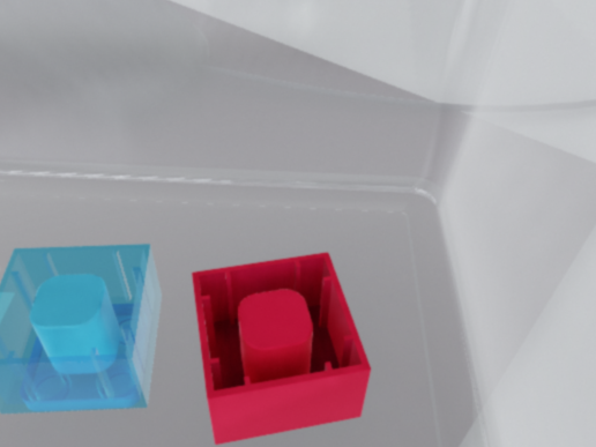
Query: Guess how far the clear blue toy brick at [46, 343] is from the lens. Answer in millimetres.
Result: approximately 118 millimetres
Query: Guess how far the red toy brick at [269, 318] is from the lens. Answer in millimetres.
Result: approximately 117 millimetres
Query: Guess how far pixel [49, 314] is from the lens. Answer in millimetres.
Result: approximately 116 millimetres
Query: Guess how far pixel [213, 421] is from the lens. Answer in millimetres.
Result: approximately 109 millimetres
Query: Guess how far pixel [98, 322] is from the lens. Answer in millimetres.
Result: approximately 118 millimetres
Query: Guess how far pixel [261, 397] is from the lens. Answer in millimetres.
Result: approximately 107 millimetres
